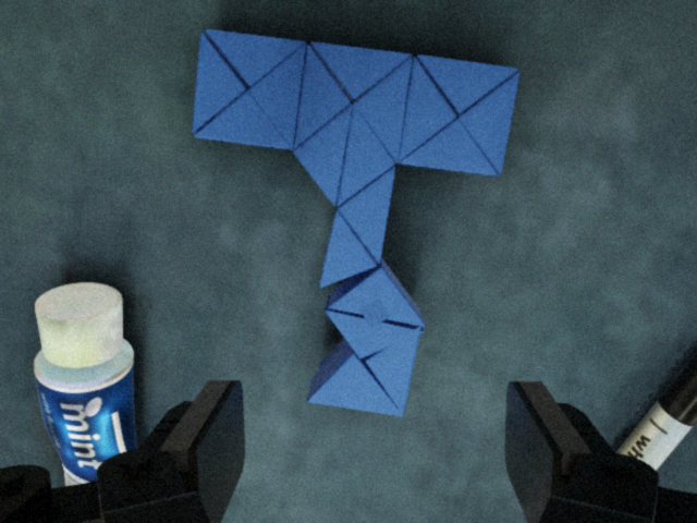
What distance is point (x=530, y=121) from the camera at? About 23.3 centimeters.
How far are point (x=405, y=102) and the blue snake puzzle @ (x=444, y=133) from each other? Around 1.6 centimeters, point to point.
Please tell me the depth of the blue snake puzzle @ (x=444, y=133) as seen from the camera. 20.8 centimeters or so.
Please report the distance between the lens and point (x=405, y=102). Maybe 20.7 centimeters.
What's the depth of point (x=439, y=353) in this frame? 27.3 centimeters, roughly.
Give me the depth of point (x=642, y=9). 21.8 centimeters from the camera.
